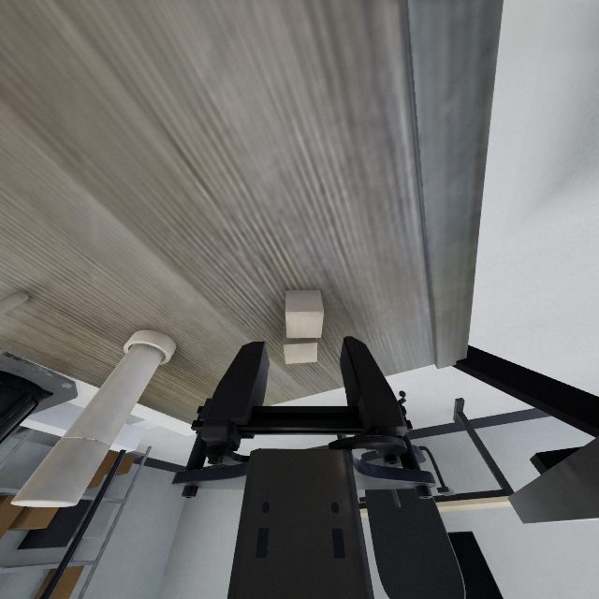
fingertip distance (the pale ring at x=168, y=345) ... 0.152 m
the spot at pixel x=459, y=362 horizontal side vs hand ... right
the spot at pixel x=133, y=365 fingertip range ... 0.157 m
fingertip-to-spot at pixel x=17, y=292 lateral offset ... left by 0.231 m
